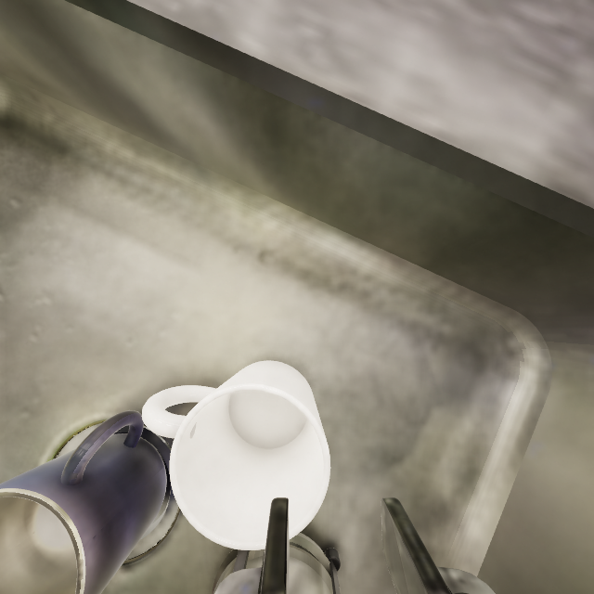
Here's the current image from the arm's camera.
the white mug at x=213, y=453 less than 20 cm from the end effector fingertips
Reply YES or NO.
YES.
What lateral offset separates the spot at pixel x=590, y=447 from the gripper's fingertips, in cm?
Right: 15.9 cm.
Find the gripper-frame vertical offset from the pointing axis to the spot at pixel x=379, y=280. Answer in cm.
Up: 10.6 cm.
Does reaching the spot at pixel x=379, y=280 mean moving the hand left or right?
Right.
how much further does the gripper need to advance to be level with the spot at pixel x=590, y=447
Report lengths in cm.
5.5 cm.
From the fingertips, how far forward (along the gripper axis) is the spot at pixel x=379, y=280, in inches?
4.5 in.
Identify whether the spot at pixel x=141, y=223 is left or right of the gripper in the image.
Left.
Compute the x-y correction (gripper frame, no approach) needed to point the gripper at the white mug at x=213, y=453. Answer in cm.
Left: 6.9 cm / down: 1.2 cm.
